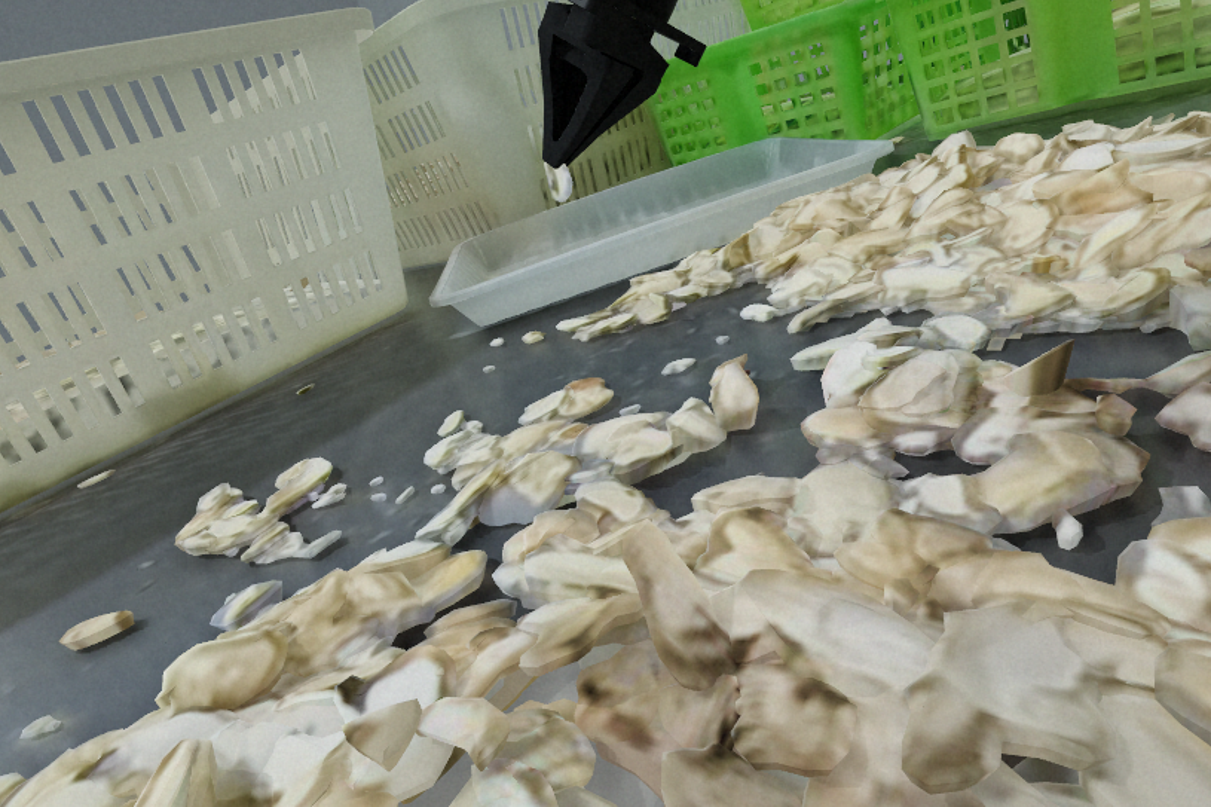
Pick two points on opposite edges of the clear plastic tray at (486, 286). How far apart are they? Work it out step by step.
Actual span ~ 26.9 cm
Opposite edges: (429, 297), (888, 141)
Span in pixels = sqrt((888 - 429)**2 + (297 - 141)**2) = 485 px
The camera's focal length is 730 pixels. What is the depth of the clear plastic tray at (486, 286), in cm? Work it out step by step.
Distance from the camera = focal length * actual span / span in pixels = 730 * 26.9 / 485 = 40.5 cm
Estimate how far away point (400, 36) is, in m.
0.52
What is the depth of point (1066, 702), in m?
0.09
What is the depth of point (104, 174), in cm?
36.4
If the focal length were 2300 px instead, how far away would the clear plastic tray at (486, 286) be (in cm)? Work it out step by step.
Distance from the camera = focal length * actual span / span in pixels = 2300 * 26.9 / 485 = 127.6 cm
